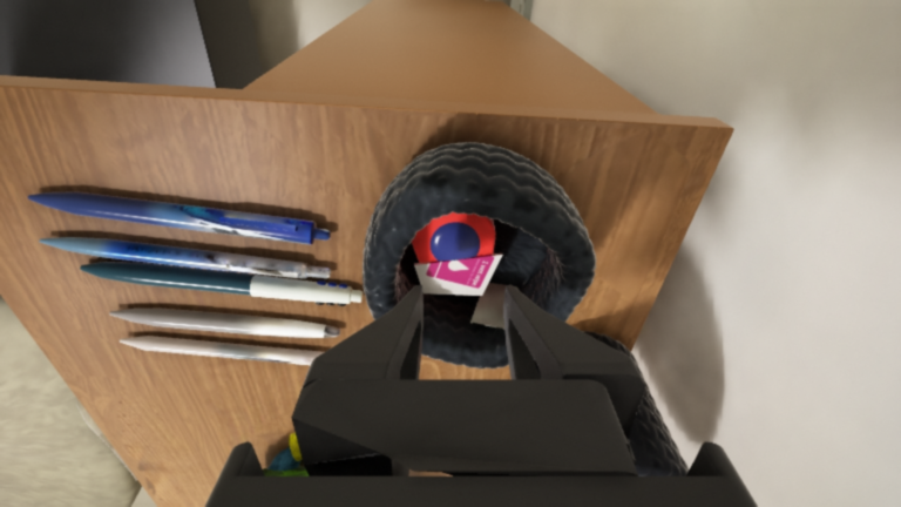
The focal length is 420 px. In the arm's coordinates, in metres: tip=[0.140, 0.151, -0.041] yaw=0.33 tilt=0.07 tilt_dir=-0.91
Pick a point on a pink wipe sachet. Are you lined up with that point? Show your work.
Pink wipe sachet: pixel (474, 279)
Spot straight below the gripper: (460, 260)
Offset right in the picture ≈ 0.007 m
Offset up in the picture ≈ -0.012 m
Picture right, in the arm's axes = (cos(yaw), sin(yaw)) = (cos(0.33), sin(0.33)) = (0.946, 0.324)
Picture up, in the arm's axes = (-sin(yaw), cos(yaw)) = (-0.324, 0.946)
Move = offset right × picture right + offset up × picture up = 0.007 × (0.946, 0.324) + (-0.012) × (-0.324, 0.946) = (0.011, -0.009) m
New position = tip + move = (0.140, 0.151) + (0.011, -0.009) = (0.151, 0.142) m
Length of the move = √(0.011² + (-0.009)²) = 0.014 m
Lined up (within 0.02 m)? 0.014 < 0.02, so yes
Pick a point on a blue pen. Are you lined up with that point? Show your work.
Blue pen: pixel (78, 207)
Spot straight below the gripper: (460, 260)
Offset right in the picture ≈ -0.181 m
Offset up in the picture ≈ 0.021 m
Picture right, in the arm's axes = (cos(yaw), sin(yaw)) = (cos(0.33), sin(0.33)) = (0.946, 0.324)
Picture up, in the arm's axes = (-sin(yaw), cos(yaw)) = (-0.324, 0.946)
Move = offset right × picture right + offset up × picture up = -0.181 × (0.946, 0.324) + 0.021 × (-0.324, 0.946) = (-0.178, -0.039) m
New position = tip + move = (0.140, 0.151) + (-0.178, -0.039) = (-0.038, 0.112) m
Length of the move = √((-0.178)² + (-0.039)²) = 0.182 m
Lined up (within 0.02 m)? 0.182 ≥ 0.02, so no
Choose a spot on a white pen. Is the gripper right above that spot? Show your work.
White pen: pixel (279, 329)
Spot straight below the gripper: (460, 260)
Offset right in the picture ≈ -0.106 m
Offset up in the picture ≈ -0.063 m
Picture right, in the arm's axes = (cos(yaw), sin(yaw)) = (cos(0.33), sin(0.33)) = (0.946, 0.324)
Picture up, in the arm's axes = (-sin(yaw), cos(yaw)) = (-0.324, 0.946)
Move = offset right × picture right + offset up × picture up = -0.106 × (0.946, 0.324) + (-0.063) × (-0.324, 0.946) = (-0.080, -0.094) m
New position = tip + move = (0.140, 0.151) + (-0.080, -0.094) = (0.060, 0.057) m
Length of the move = √((-0.080)² + (-0.094)²) = 0.123 m
Lined up (within 0.02 m)? 0.123 ≥ 0.02, so no
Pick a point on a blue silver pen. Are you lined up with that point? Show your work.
Blue silver pen: pixel (190, 257)
Spot straight below the gripper: (460, 260)
Offset right in the picture ≈ -0.140 m
Offset up in the picture ≈ -0.010 m
Picture right, in the arm's axes = (cos(yaw), sin(yaw)) = (cos(0.33), sin(0.33)) = (0.946, 0.324)
Picture up, in the arm's axes = (-sin(yaw), cos(yaw)) = (-0.324, 0.946)
Move = offset right × picture right + offset up × picture up = -0.140 × (0.946, 0.324) + (-0.010) × (-0.324, 0.946) = (-0.129, -0.055) m
New position = tip + move = (0.140, 0.151) + (-0.129, -0.055) = (0.011, 0.096) m
Length of the move = √((-0.129)² + (-0.055)²) = 0.140 m
Lined up (within 0.02 m)? 0.140 ≥ 0.02, so no
